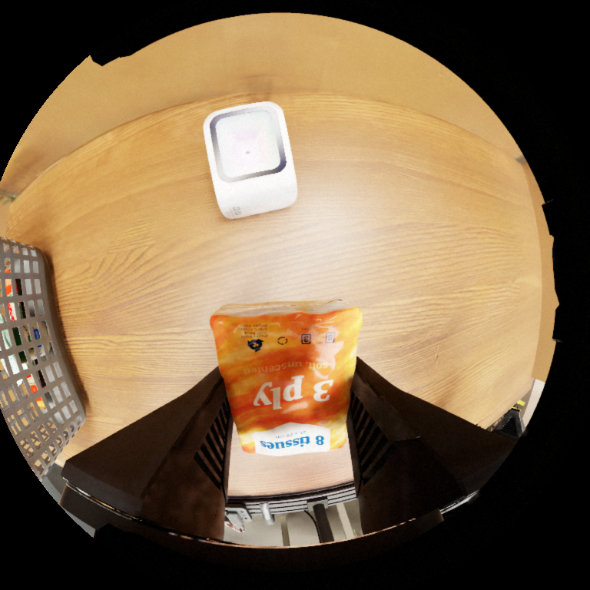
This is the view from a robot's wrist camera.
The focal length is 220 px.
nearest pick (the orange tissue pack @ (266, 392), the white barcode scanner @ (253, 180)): The orange tissue pack.
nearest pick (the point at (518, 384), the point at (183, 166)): The point at (183, 166).
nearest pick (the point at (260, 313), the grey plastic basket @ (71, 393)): The point at (260, 313).
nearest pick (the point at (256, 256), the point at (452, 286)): The point at (256, 256).
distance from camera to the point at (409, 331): 30.7 cm.
